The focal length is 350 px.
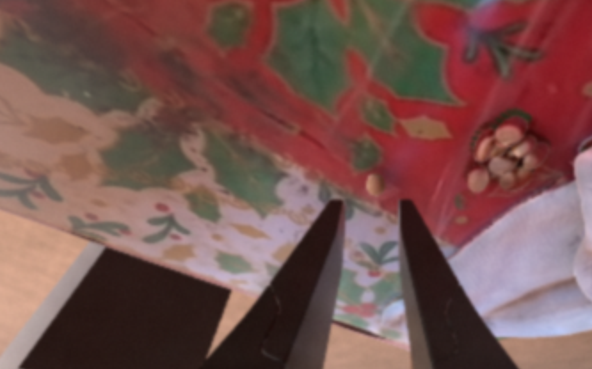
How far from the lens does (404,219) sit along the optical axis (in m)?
0.096

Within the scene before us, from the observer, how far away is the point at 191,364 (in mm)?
420

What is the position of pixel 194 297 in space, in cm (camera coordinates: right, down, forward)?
(-9.2, 11.9, 45.0)

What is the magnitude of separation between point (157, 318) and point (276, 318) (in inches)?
14.72

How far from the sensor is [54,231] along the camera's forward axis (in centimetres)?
178.8

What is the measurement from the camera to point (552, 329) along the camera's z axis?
0.154 m

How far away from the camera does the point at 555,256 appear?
12.4cm

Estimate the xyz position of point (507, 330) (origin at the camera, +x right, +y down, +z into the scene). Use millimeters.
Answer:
(110, 74, 163)

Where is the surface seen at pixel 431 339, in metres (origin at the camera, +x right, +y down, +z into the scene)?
(0.028, 0.030, 0.067)

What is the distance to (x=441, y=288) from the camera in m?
0.075

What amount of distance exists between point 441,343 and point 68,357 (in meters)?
0.378

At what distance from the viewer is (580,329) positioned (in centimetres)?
14.9

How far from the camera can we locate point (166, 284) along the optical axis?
43.8 centimetres

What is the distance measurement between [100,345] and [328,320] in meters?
0.344

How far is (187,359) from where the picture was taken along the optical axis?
16.54 inches
